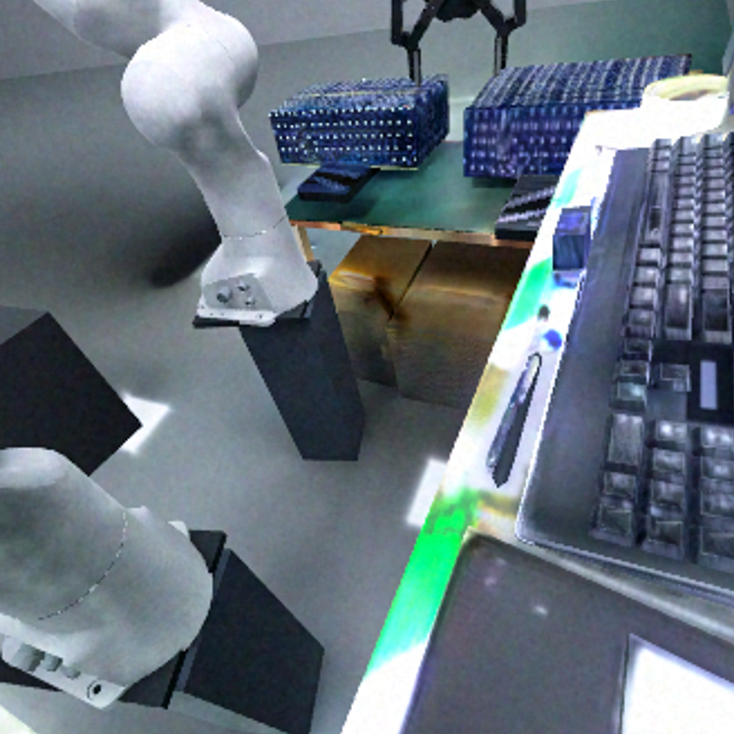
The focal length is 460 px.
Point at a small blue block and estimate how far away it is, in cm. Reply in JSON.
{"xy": [573, 227], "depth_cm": 34.0}
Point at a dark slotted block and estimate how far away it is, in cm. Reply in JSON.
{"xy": [336, 180], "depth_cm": 106.0}
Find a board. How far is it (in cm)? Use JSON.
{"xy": [354, 137], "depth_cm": 105.3}
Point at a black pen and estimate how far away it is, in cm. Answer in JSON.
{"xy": [511, 435], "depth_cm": 26.2}
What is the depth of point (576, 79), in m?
0.889
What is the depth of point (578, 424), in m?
0.259
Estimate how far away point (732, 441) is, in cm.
22.3
